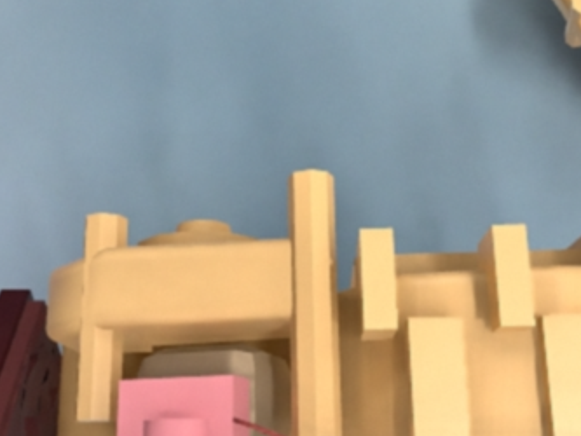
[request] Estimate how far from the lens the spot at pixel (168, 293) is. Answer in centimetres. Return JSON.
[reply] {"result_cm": 7.7}
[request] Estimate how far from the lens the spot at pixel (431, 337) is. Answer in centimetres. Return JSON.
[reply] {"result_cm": 6.7}
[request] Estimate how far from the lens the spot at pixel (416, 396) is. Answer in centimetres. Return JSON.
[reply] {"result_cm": 6.6}
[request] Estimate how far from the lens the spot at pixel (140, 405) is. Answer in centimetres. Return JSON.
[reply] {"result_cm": 7.2}
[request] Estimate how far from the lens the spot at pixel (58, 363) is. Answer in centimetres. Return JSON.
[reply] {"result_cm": 10.3}
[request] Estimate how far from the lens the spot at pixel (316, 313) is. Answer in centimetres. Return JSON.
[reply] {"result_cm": 7.3}
